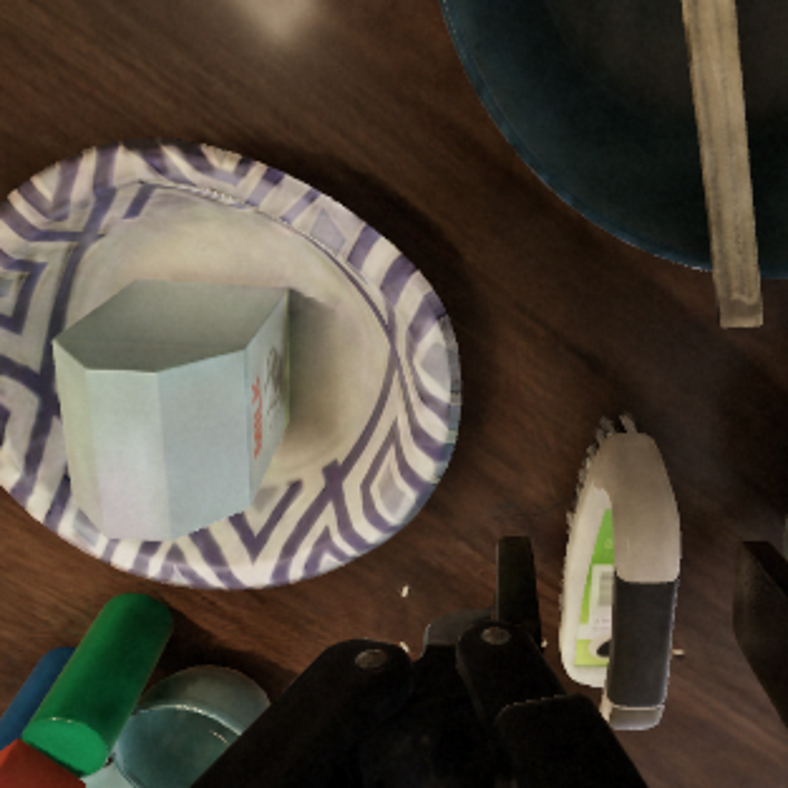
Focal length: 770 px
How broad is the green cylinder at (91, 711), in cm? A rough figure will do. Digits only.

3

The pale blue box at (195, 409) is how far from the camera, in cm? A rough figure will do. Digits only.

20

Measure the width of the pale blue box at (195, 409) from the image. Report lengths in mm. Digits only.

73

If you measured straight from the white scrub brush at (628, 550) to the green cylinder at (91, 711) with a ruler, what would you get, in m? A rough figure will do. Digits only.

0.19

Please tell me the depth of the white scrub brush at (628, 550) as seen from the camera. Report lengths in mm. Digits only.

231

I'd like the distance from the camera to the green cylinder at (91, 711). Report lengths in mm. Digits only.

258

